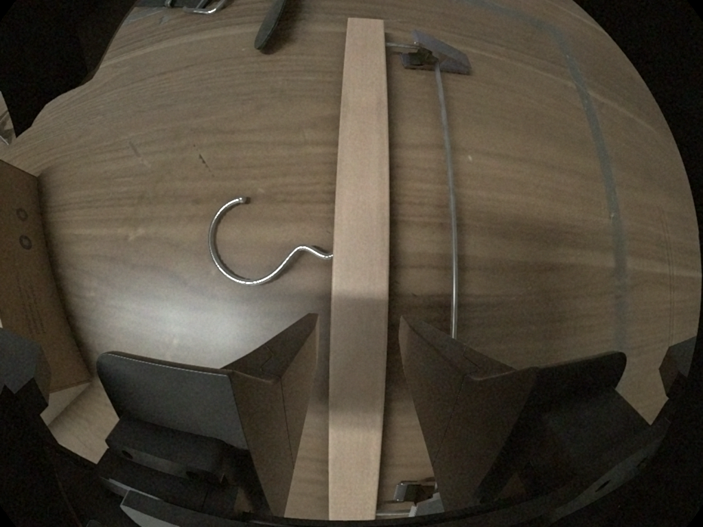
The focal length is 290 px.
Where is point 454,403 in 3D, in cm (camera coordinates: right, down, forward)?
(2.5, 3.4, 6.3)

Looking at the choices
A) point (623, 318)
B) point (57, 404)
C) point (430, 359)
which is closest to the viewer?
point (430, 359)

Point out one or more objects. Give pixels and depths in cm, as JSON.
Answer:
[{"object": "light wooden bar", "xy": [370, 289], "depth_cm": 14.0}]

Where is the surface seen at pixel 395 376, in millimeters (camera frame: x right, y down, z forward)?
(24, 61, 151)

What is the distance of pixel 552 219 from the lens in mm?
166

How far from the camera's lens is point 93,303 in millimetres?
147

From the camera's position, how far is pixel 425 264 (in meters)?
0.159

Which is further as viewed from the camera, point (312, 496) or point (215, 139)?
point (215, 139)

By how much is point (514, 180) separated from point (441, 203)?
58 mm

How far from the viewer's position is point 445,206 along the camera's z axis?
16.3 cm

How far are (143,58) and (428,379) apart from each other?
31.7 cm

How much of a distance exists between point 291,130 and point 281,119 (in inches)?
0.44

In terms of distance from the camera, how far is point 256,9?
7.11 inches

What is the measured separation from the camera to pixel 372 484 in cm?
12.8

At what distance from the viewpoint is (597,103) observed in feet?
0.606

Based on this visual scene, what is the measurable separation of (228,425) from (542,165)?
22.5 cm

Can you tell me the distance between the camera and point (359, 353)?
5.38 inches
